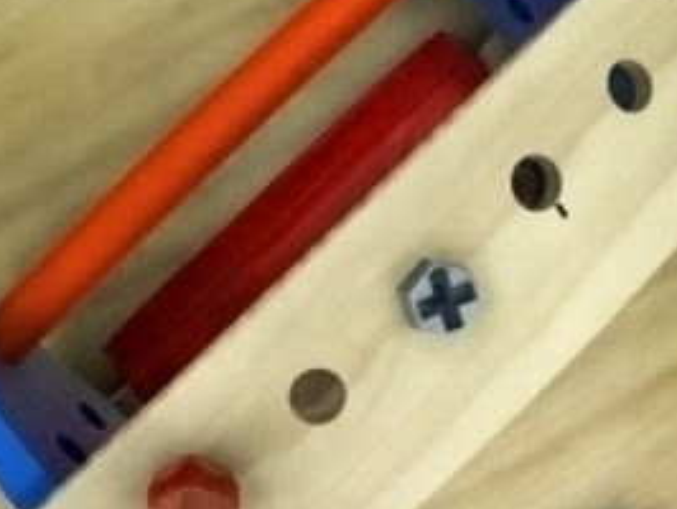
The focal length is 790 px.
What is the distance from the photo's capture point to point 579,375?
0.341m

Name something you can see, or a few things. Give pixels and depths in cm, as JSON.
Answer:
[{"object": "grey bolt", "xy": [456, 301], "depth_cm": 19.8}]

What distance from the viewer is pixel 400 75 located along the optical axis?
312 mm

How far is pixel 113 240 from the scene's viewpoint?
0.775 feet

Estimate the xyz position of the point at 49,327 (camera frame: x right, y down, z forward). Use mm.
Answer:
(-91, 22, 238)

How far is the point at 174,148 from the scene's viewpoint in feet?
0.780

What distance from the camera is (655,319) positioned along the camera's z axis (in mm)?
346

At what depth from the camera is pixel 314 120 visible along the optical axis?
31.3 centimetres

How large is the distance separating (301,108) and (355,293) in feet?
0.438

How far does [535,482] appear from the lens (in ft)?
1.123

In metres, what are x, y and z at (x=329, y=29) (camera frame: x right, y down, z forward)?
(-0.001, -0.071, 0.243)

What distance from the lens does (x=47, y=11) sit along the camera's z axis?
292 mm
